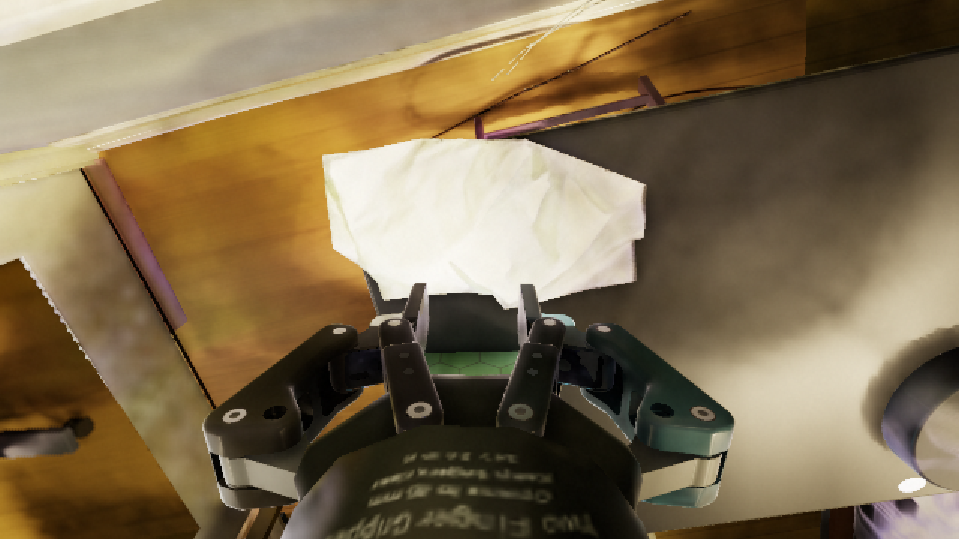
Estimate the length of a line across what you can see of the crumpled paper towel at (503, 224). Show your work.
Physical size ≈ 20.6 cm
Edges: (329, 224), (643, 224)
Size in the image = 643 - 329 = 314 px
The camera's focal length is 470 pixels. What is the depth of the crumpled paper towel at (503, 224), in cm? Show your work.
Distance from the camera = focal length × physical size / size in the image = 470 × 20.6 / 314 = 30.8 cm
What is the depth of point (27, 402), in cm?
76.6
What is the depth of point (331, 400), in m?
0.164
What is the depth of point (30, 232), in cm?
82.6
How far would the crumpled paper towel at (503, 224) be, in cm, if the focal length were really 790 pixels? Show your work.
Distance from the camera = focal length × physical size / size in the image = 790 × 20.6 / 314 = 51.8 cm
